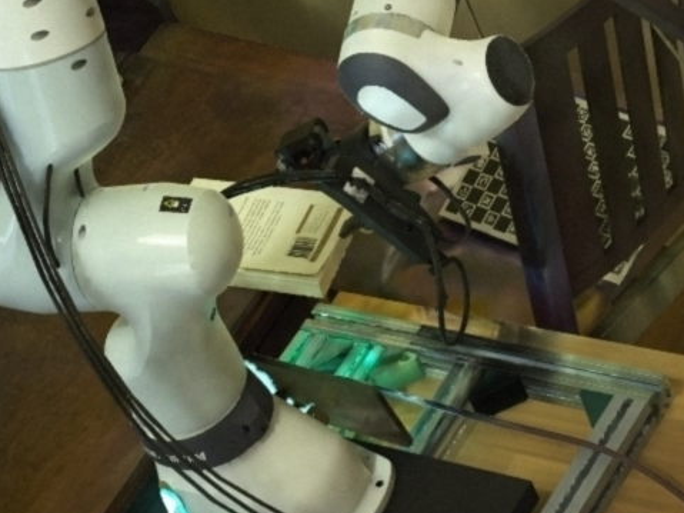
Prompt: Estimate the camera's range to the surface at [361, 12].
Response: 2.67 m

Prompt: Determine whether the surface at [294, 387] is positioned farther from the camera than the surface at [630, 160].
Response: no

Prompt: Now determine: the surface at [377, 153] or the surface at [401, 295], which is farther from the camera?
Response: the surface at [401, 295]

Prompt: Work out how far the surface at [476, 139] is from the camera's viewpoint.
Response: 2.69 m

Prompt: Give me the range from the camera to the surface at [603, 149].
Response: 3.00 m

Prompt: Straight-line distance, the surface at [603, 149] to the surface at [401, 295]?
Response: 0.43 m

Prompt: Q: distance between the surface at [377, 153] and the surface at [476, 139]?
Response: 0.11 m

